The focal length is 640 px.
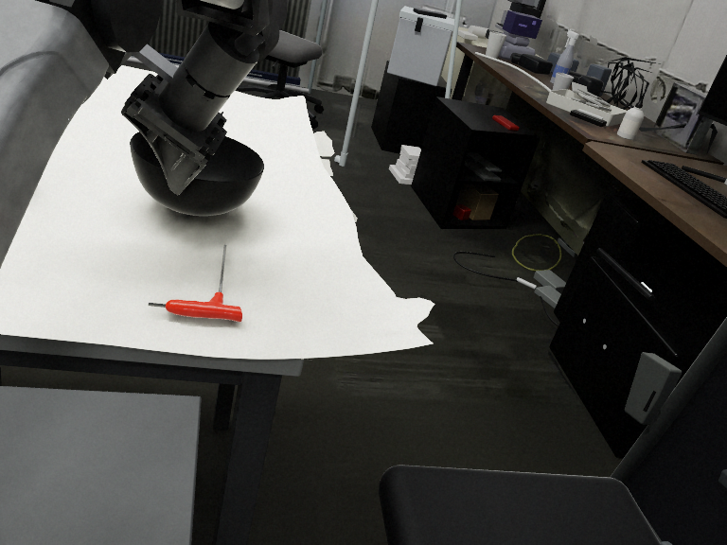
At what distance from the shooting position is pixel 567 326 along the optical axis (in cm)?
228.6

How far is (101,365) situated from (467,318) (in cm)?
193.4

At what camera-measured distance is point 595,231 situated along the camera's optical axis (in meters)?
2.408

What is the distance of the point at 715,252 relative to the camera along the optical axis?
169.9cm

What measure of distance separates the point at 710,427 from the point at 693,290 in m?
1.296

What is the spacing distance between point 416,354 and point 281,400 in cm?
54.6

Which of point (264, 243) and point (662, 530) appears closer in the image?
point (264, 243)

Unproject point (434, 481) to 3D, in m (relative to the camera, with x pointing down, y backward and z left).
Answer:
(0.335, -1.025, -0.113)

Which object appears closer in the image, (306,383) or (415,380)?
(306,383)

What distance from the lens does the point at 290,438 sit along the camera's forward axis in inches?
67.41

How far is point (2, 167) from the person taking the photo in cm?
31.8

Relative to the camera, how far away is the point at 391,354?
2143mm

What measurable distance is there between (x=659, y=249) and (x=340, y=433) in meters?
1.316

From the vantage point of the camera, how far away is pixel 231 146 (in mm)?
882

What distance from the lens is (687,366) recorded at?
5.794 ft

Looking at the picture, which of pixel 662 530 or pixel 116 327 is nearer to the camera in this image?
pixel 116 327

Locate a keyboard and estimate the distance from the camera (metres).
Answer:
(704, 197), 2.022 metres

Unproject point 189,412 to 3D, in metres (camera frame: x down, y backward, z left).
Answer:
(0.117, -0.535, 0.146)
